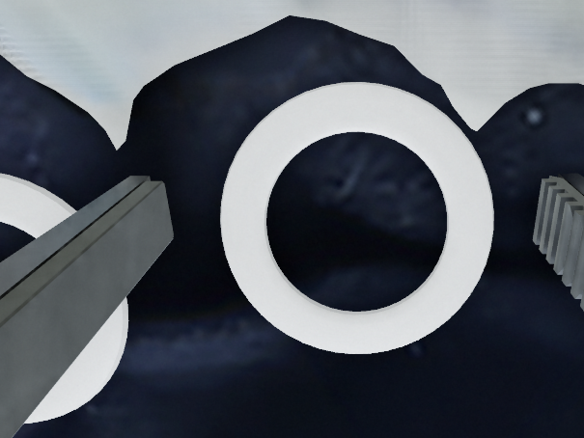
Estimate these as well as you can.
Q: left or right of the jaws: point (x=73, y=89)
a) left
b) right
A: a
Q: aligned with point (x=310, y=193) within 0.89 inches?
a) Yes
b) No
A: a
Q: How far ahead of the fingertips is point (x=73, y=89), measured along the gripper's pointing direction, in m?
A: 0.009 metres
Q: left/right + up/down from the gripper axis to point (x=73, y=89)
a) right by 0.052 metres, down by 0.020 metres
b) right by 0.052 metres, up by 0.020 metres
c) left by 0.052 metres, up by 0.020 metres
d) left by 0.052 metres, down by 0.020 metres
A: c
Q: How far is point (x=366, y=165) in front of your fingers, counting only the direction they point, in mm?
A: 16 millimetres
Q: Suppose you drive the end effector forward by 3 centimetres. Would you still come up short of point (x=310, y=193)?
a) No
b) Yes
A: a
